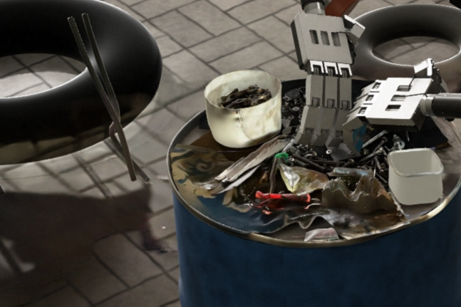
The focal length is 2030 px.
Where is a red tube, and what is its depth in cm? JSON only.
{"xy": [286, 197], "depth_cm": 385.2}
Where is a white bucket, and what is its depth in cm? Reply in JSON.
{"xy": [256, 117], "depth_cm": 400.1}
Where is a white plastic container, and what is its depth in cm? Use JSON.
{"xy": [415, 171], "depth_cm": 390.8}
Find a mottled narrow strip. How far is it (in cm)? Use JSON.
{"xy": [272, 183], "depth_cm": 392.0}
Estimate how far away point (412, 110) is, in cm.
379.7
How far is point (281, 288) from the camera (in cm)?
382.9
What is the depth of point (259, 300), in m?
3.865
